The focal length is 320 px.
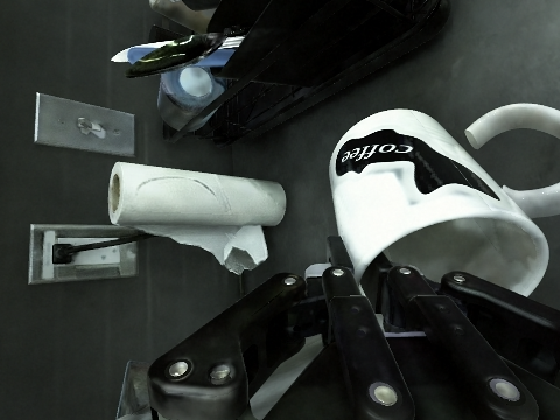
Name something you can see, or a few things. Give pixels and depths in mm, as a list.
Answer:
- black cable (70, 250): 352 mm
- paper towel roll (221, 200): 387 mm
- white mug (410, 203): 127 mm
- black dish rack (317, 20): 235 mm

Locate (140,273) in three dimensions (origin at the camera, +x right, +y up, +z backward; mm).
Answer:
(-185, -86, -447)

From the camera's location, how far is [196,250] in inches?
19.69

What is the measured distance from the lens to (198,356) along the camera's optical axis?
3.15 inches

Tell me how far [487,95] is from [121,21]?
0.515 metres

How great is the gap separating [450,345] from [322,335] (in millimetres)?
53

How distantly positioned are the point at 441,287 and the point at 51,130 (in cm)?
47.0

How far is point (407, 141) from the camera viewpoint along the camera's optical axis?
0.528 ft

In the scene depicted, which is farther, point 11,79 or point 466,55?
point 11,79

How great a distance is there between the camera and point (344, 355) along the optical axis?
0.246 ft

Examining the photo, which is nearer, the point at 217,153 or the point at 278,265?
the point at 278,265

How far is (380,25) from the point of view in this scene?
0.265m

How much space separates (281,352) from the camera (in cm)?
11.2

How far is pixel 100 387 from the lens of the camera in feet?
1.297

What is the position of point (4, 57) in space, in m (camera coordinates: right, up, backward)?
(-0.326, 0.181, -0.407)

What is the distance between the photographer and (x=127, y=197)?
32.6cm

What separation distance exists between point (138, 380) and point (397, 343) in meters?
0.155
